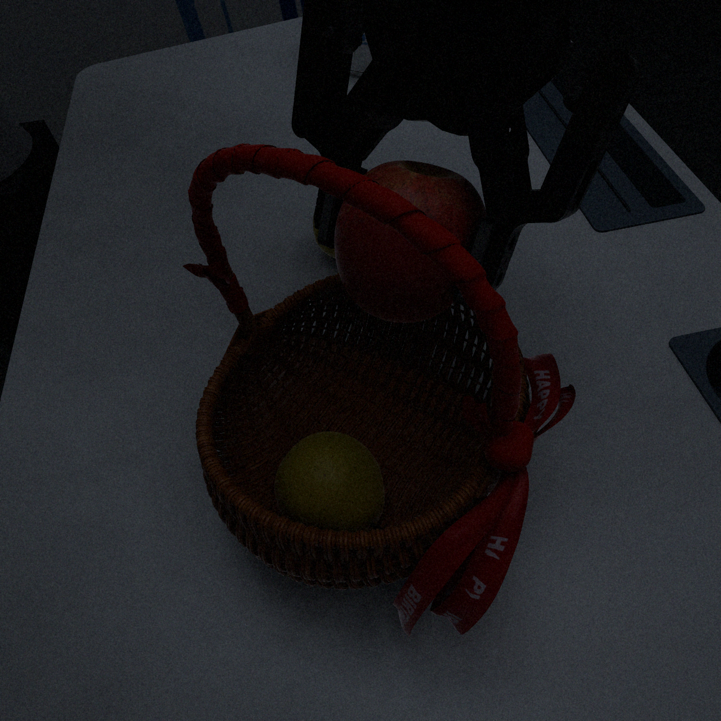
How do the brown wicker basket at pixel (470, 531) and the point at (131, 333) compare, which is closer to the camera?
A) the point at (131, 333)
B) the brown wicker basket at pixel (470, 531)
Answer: B
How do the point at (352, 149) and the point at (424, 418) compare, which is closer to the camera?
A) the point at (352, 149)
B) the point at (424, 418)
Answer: A
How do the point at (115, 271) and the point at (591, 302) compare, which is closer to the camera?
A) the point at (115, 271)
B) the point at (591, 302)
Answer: B
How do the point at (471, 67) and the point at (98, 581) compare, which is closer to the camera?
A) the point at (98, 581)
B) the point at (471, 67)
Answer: B
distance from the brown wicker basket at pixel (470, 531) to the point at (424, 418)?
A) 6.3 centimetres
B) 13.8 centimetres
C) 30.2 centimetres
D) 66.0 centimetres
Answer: B
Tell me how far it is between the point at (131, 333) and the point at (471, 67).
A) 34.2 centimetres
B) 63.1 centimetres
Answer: A
